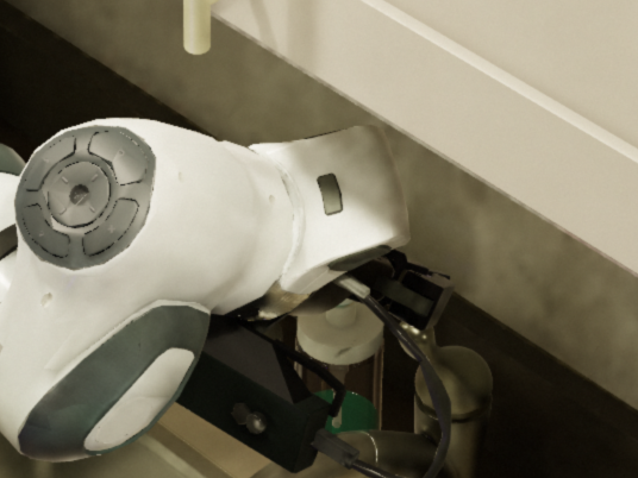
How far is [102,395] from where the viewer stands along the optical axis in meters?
1.166

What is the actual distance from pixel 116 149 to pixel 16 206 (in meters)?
0.056

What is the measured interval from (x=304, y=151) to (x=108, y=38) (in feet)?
2.161

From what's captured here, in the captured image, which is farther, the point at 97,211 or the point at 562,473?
the point at 562,473

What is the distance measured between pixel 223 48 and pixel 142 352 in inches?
25.06

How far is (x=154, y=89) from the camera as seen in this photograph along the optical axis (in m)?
1.861

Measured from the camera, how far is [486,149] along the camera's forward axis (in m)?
1.054

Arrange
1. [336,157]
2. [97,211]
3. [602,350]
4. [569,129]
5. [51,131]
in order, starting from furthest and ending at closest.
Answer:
[51,131]
[602,350]
[336,157]
[97,211]
[569,129]

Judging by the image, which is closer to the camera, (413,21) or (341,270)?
(413,21)

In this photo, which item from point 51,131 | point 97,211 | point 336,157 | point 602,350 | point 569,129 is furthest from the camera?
point 51,131

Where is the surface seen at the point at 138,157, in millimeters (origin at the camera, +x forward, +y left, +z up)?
(1127, 83, 37)

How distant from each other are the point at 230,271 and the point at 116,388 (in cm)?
7.9

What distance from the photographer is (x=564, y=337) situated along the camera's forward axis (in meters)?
1.647

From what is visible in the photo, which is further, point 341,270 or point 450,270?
point 450,270

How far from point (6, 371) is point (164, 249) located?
0.343 ft

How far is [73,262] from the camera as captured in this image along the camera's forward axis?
112.3 centimetres

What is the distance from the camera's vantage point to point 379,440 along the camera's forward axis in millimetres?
1514

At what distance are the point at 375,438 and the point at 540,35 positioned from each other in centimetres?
55.2

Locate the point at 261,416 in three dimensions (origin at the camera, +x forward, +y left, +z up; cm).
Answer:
(126.7, 3.0, -9.2)

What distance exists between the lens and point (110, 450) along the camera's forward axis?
1.210m

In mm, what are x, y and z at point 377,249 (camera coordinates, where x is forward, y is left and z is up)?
(1230, -30, -5)

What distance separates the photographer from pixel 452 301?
169.9cm

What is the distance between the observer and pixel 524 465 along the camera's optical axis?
1.707 metres
